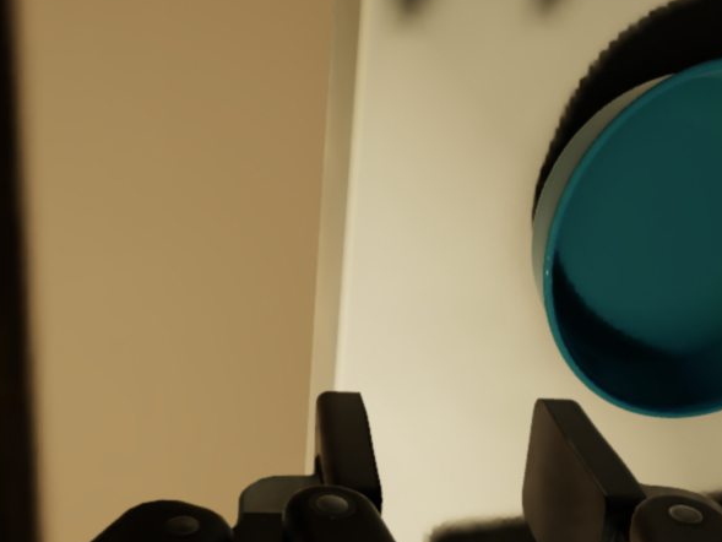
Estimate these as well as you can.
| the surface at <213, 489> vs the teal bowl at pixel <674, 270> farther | The surface at <213, 489>. |
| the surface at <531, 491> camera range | 17.2 centimetres. |
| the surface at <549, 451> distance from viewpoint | 16.3 centimetres. |
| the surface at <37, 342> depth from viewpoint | 54.1 centimetres. |
